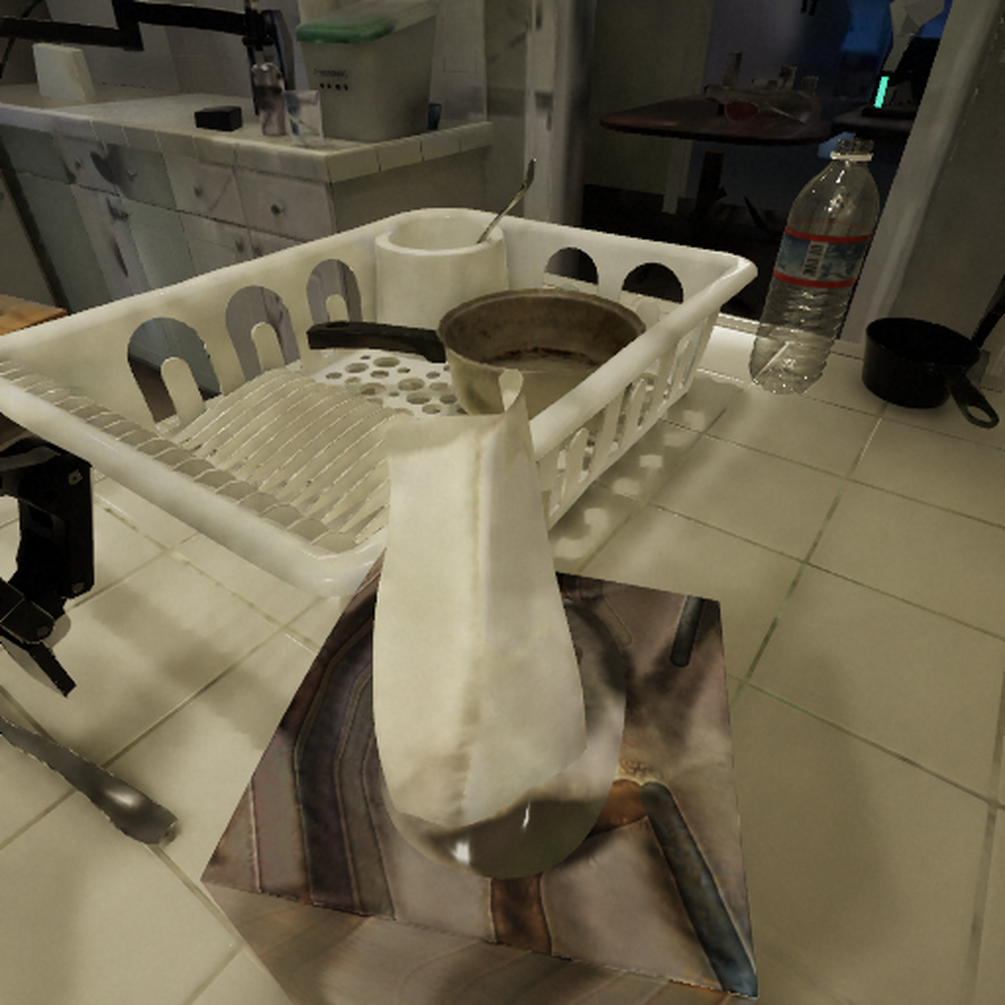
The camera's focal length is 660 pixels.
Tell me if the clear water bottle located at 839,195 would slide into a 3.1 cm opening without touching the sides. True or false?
false
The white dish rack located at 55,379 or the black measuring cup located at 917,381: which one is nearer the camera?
white dish rack
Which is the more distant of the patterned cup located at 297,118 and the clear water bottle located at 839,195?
patterned cup
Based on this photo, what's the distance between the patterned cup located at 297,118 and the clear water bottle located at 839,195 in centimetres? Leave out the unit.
140
